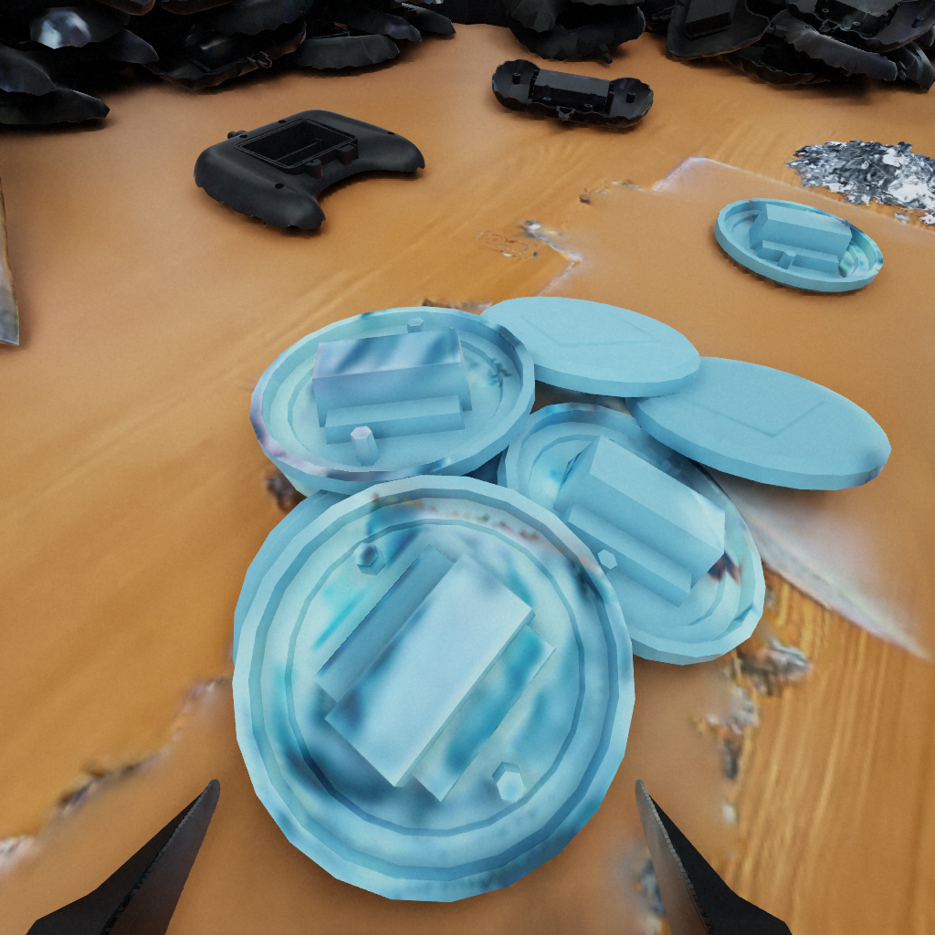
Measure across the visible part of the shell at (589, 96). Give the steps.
True size ≈ 12.4 cm
Opposite edges: (491, 81), (651, 107)
Apparent size = √((651 − 491)² + (107 − 81)²) = 162 px
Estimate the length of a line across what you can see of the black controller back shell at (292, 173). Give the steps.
True size ≈ 11.9 cm
Opposite edges: (211, 197), (409, 140)
Apparent size = √((409 − 211)² + (197 − 140)²) = 206 px
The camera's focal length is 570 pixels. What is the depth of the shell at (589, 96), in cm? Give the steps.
Depth = focal length × true size / apparent size = 570 × 12.4 / 162 = 43.6 cm
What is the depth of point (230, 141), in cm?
32.0
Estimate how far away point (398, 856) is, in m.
0.121
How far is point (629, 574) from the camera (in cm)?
16.4
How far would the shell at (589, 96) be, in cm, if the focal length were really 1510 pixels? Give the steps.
Depth = focal length × true size / apparent size = 1510 × 12.4 / 162 = 115.6 cm
